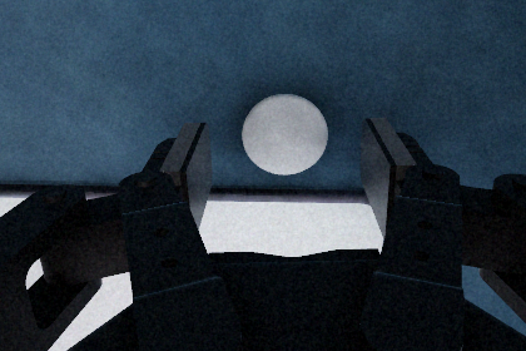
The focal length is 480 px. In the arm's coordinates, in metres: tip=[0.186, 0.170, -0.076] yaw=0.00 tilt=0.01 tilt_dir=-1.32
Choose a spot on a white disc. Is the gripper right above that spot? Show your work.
White disc: pixel (288, 128)
Where the gripper would land: (285, 141)
Error right in the picture ≈ 0.001 m
Error up in the picture ≈ 0.004 m
Picture right, in the arm's axes = (cos(yaw), sin(yaw)) = (cos(0.00), sin(0.00)) = (1.000, 0.000)
Picture up, in the arm's axes = (-sin(yaw), cos(yaw)) = (0.000, 1.000)
Move = error right * picture right + error up * picture up = 0.001 * (1.000, 0.000) + 0.004 * (0.000, 1.000) = (0.001, 0.004) m
Target = tip + move = (0.186, 0.170) + (0.001, 0.004) = (0.187, 0.174) m
Distance to move = sqrt(0.001^2 + 0.004^2) = 0.004 m
Lined up (within 0.02 m)? 0.004 < 0.02, so yes
